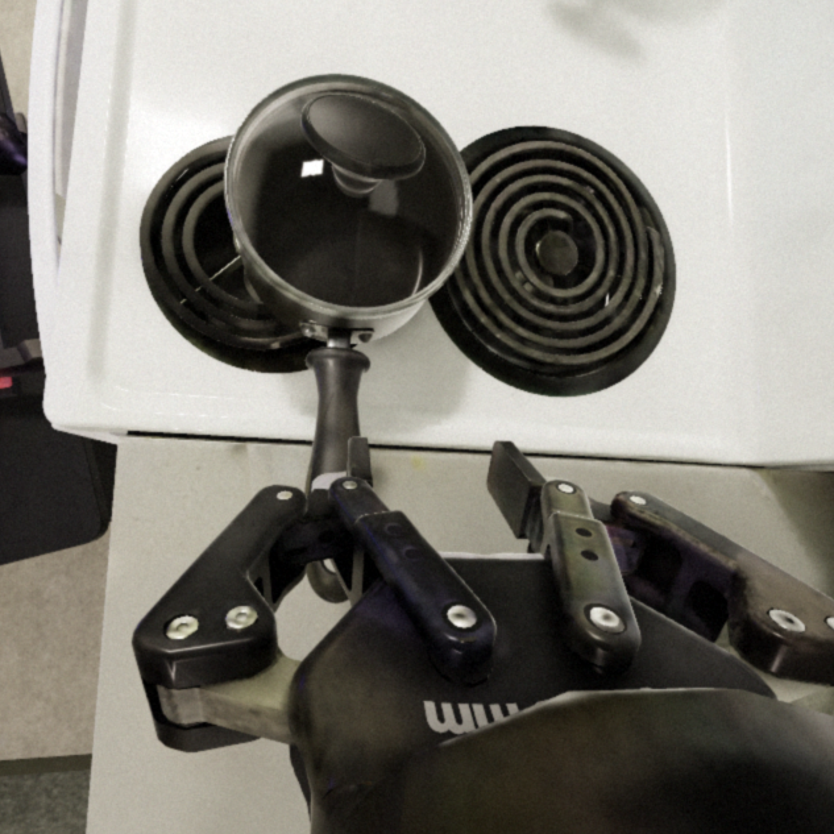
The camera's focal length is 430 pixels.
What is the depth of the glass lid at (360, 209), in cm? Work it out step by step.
Actual size ≈ 15.0 cm
Edge pixels: (255, 104), (440, 288)
Size in the image = √((440 − 255)² + (288 − 104)²) = 261 px
Distance from the camera = focal length × actual size / size in the image = 430 × 15.0 / 261 = 24.7 cm
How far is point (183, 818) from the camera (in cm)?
28.8
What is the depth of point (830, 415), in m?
0.321
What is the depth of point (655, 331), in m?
0.374
